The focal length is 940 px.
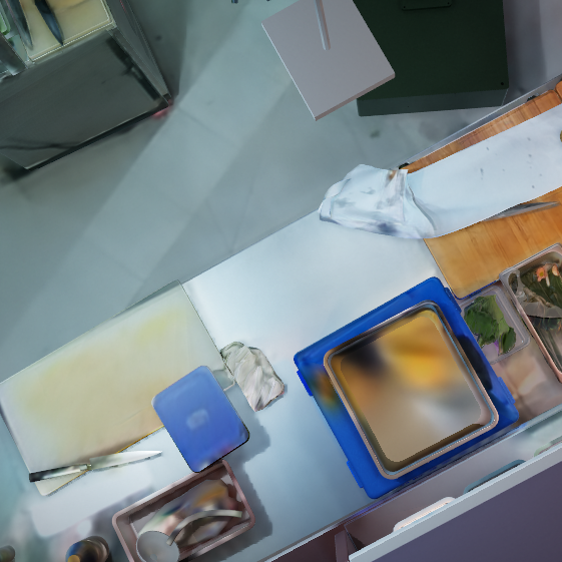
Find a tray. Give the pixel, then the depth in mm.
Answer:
[401,473], 2168 mm

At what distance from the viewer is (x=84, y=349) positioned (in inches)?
101.03

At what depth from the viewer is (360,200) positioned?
8.284 ft

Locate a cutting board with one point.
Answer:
(104, 419)

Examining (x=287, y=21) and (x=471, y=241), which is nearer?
(x=287, y=21)

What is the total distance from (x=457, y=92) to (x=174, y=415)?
1.48m

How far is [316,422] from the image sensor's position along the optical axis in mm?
2483

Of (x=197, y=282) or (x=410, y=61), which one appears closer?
(x=197, y=282)

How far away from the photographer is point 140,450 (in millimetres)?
2531

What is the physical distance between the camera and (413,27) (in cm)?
317.5

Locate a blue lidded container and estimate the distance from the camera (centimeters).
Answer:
[187, 413], 242.3 centimeters

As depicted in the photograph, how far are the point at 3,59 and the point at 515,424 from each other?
1.71m

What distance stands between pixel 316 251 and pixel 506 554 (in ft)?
3.10

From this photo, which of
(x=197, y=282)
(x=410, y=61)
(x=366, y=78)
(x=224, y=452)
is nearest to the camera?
(x=366, y=78)

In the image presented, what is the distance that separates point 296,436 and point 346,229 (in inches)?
22.38

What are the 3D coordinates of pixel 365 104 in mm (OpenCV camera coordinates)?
(290, -607, 3216)

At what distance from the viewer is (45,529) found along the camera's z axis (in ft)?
8.32

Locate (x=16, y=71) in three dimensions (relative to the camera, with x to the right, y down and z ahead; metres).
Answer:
(-0.764, -0.605, 2.700)

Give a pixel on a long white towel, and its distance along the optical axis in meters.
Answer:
(417, 195), 2.475 meters

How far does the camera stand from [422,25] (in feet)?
10.41

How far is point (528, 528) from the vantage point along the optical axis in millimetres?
1964
